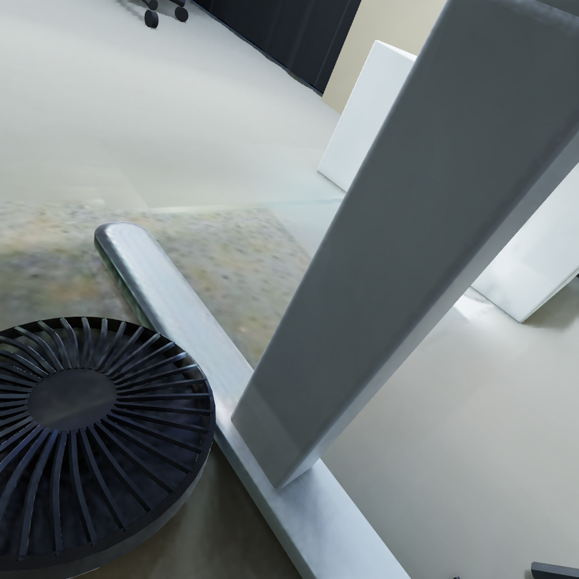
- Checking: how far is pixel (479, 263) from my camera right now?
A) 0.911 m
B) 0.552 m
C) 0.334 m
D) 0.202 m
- D)
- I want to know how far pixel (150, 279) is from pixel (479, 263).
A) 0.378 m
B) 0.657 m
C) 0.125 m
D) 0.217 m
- A)
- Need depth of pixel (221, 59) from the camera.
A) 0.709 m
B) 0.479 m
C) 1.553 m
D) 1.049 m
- C)
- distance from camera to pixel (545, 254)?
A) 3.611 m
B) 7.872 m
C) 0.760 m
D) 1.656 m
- C)
